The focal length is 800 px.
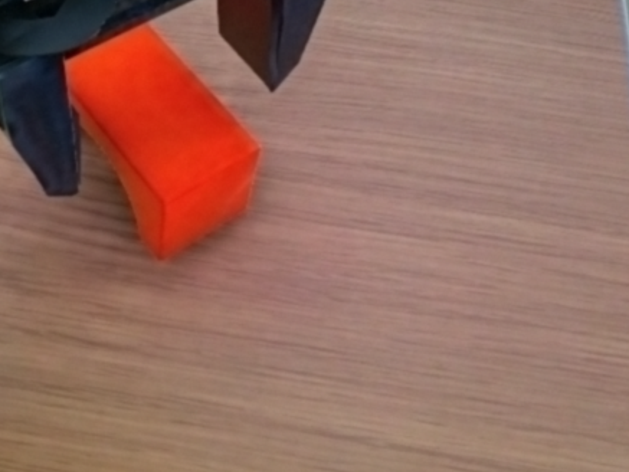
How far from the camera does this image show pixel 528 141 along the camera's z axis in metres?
0.247

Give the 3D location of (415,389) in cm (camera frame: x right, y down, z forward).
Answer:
(2.4, 3.7, 20.1)

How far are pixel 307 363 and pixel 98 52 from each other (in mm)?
93

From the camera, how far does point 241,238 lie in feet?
0.693

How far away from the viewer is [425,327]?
20.9cm

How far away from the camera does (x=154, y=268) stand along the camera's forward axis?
20.2cm

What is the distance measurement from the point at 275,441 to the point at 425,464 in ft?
0.115

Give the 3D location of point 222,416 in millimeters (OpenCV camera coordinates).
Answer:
(-22, 42, 187)

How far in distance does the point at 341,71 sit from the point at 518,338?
0.309 feet

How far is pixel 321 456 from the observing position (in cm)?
18.8

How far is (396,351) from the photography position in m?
0.204

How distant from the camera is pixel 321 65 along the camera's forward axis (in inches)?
9.71

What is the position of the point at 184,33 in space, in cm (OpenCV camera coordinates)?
(-4.0, -6.3, 24.3)

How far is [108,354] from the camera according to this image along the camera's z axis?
188 mm

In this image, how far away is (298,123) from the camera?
0.234 metres
